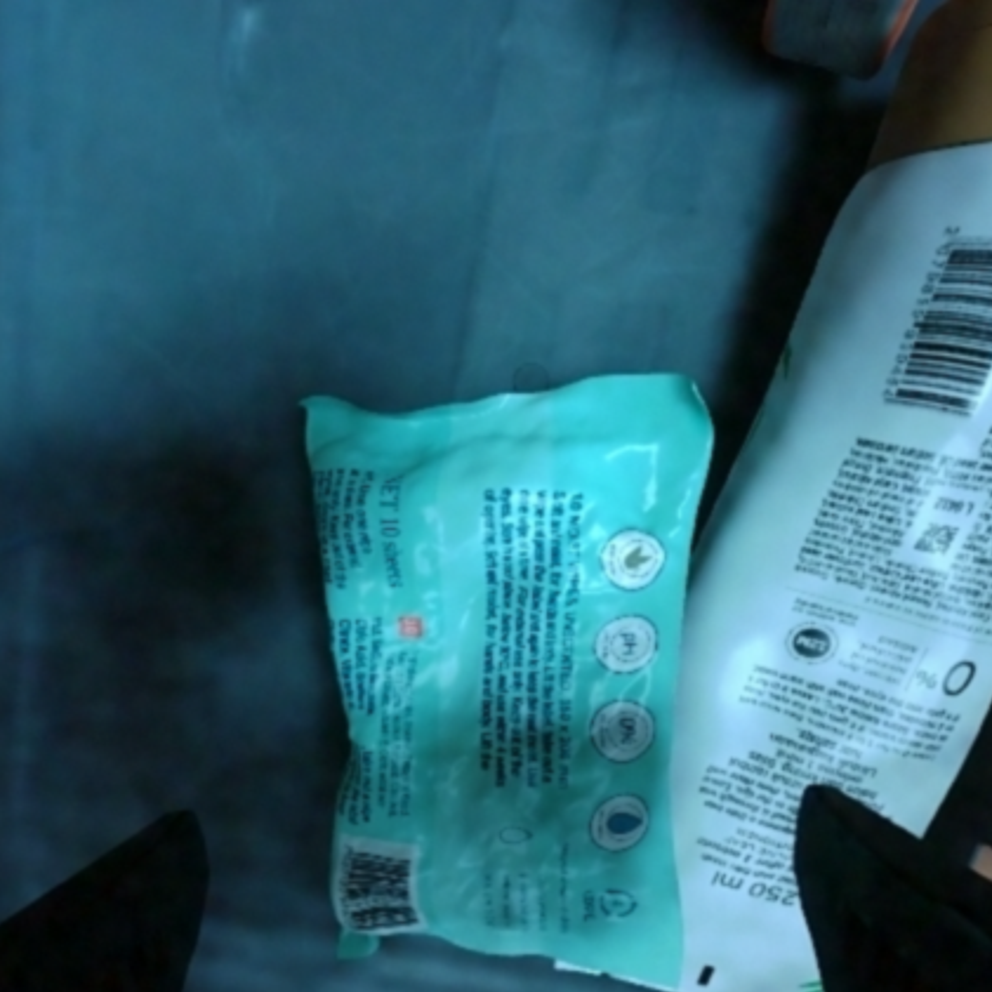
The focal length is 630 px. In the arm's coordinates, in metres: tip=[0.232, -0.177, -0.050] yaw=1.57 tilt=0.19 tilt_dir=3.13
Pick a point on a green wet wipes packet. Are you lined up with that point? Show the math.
Green wet wipes packet: pixel (561, 623)
Where the gripper would land: (484, 733)
Offset right in the image ≈ 0.015 m
Offset up in the image ≈ 0.023 m
Image right, in the arm's axes = (cos(yaw), sin(yaw)) = (cos(1.57), sin(1.57)) = (0.001, 1.000)
Image up, in the arm's axes = (-sin(yaw), cos(yaw)) = (-1.000, 0.001)
Move = offset right * image right + offset up * image up = 0.015 * (0.001, 1.000) + 0.023 * (-1.000, 0.001) = (-0.023, 0.015) m
New position = tip + move = (0.232, -0.177) + (-0.023, 0.015) = (0.209, -0.162) m
Length of the move = sqrt((-0.023)^2 + 0.015^2) = 0.027 m
Lined up (within 0.02 m)? 0.027 >= 0.02, so no
